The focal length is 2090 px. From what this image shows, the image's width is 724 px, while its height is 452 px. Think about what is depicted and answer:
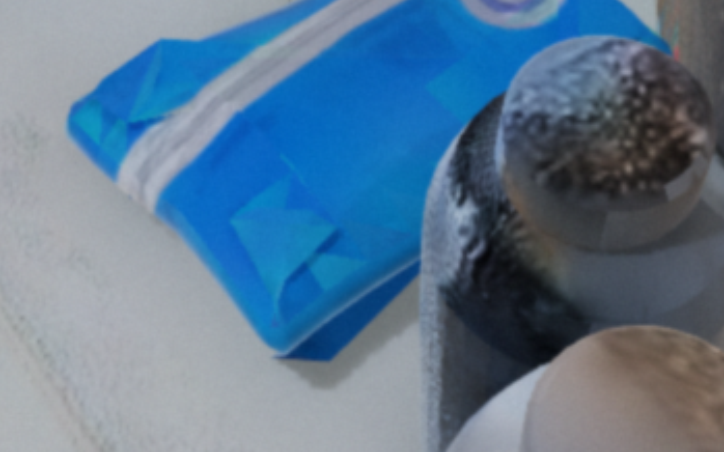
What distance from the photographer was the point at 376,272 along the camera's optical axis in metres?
0.686

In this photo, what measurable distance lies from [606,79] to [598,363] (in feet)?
0.338

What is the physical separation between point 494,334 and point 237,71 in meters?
0.209

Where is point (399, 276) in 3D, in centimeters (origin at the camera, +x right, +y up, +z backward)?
(1.3, -1.8, -73.8)

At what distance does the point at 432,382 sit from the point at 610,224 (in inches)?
4.46

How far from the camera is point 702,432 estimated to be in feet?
1.418

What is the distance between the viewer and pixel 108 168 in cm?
72.2

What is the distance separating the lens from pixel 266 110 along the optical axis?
70.4cm

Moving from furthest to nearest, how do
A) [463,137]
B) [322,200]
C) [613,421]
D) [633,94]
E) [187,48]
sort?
[187,48] → [322,200] → [463,137] → [633,94] → [613,421]

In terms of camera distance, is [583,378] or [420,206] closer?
[583,378]

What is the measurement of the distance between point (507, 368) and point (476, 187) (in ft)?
0.161

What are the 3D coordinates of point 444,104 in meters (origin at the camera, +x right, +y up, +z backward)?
(0.028, 0.041, -0.702)

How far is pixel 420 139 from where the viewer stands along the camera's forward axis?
2.280 feet

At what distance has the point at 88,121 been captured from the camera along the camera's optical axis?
2.388ft

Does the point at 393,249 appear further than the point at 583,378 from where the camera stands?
Yes

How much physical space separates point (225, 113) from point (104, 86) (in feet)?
0.165

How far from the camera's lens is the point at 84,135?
0.728m

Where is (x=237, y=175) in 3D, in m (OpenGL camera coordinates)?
(-0.041, 0.017, -0.687)

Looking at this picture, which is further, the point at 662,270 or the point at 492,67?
the point at 492,67

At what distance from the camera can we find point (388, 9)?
73.0 centimetres

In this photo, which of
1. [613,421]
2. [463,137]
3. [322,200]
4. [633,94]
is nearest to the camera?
[613,421]

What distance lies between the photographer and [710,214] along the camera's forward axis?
53.4cm

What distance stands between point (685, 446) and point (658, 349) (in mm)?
23
